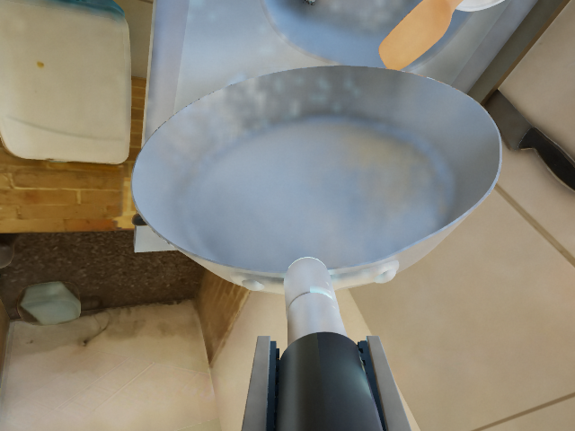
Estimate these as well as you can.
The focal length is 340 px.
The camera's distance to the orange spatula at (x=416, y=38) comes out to 409 mm.
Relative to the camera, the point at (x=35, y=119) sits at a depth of 754 mm.
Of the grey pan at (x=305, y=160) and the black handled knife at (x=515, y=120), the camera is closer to the grey pan.
